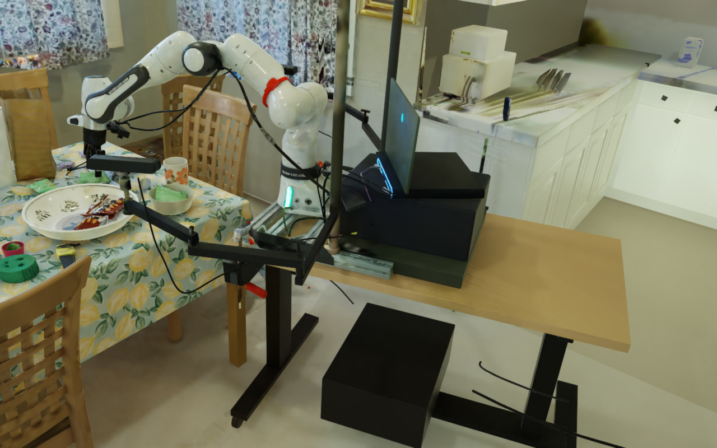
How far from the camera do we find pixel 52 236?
5.655 feet

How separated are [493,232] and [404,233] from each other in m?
0.416

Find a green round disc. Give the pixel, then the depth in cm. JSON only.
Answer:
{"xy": [8, 265], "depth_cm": 158.6}

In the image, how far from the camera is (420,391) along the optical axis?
195.1cm

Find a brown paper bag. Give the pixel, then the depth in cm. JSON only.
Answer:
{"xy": [28, 149], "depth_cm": 207.7}

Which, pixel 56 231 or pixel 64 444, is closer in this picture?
pixel 64 444

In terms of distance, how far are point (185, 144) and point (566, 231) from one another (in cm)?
168.3

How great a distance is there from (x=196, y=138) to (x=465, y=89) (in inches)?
48.97

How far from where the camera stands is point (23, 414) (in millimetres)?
1407

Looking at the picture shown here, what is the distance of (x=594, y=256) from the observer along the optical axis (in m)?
1.891

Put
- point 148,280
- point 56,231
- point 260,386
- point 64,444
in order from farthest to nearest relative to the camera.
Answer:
point 260,386 → point 148,280 → point 56,231 → point 64,444

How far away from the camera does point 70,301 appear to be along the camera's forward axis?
135.7 centimetres

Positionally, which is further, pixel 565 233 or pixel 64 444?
pixel 565 233

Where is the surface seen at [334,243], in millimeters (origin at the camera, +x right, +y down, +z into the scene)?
(-71, 58, 1719)

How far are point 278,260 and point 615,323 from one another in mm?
909

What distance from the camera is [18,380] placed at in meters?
1.351

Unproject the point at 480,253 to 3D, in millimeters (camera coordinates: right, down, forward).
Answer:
(383, 93, 1866)

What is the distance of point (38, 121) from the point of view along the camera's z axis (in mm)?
2053

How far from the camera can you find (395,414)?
6.347 ft

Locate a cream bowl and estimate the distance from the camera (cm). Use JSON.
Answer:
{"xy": [168, 210], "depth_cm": 193.9}

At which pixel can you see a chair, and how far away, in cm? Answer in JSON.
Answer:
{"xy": [64, 416], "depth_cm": 151.6}
